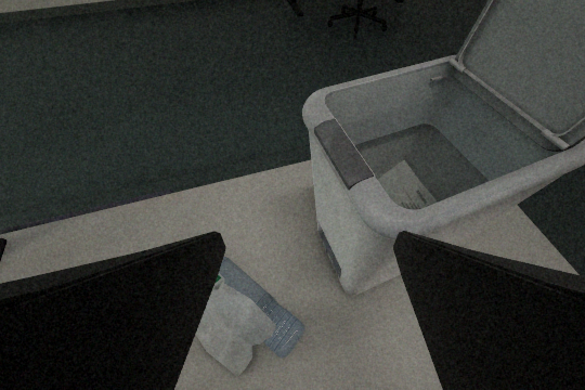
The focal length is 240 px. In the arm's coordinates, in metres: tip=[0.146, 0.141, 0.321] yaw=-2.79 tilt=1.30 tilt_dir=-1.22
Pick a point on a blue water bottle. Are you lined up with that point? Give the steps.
Blue water bottle: pixel (237, 277)
Going straight down, the gripper lands at: (310, 322)
Gap right in the picture ≈ -0.133 m
Gap up in the picture ≈ 0.068 m
Picture right, in the arm's axes = (cos(yaw), sin(yaw)) = (cos(-2.79), sin(-2.79)) = (-0.939, -0.344)
Picture up, in the arm's axes = (-sin(yaw), cos(yaw)) = (0.344, -0.939)
Move = gap right × picture right + gap up × picture up = -0.133 × (-0.939, -0.344) + 0.068 × (0.344, -0.939) = (0.148, -0.018) m
New position = tip + move = (0.146, 0.141) + (0.148, -0.018) = (0.294, 0.123) m
Distance to move = √(0.148² + (-0.018)²) = 0.149 m
Lined up (within 0.02 m)? 0.149 ≥ 0.02, so no
